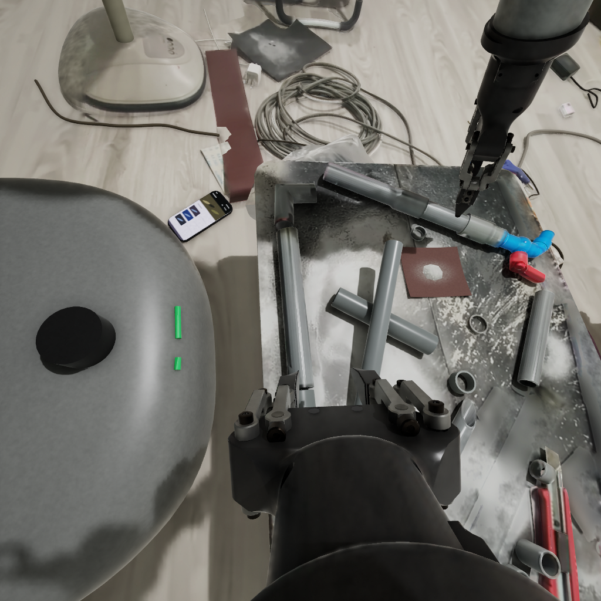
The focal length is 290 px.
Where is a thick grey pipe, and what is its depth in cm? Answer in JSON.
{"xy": [284, 243], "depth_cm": 36.9}
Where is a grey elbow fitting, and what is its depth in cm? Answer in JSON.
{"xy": [289, 196], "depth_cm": 39.9}
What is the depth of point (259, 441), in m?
0.11
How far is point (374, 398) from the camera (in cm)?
16.4
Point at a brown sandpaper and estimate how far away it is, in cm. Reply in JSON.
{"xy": [422, 286], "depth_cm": 40.3}
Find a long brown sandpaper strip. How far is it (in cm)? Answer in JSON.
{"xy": [231, 103], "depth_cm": 85.3}
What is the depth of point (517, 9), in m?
0.21
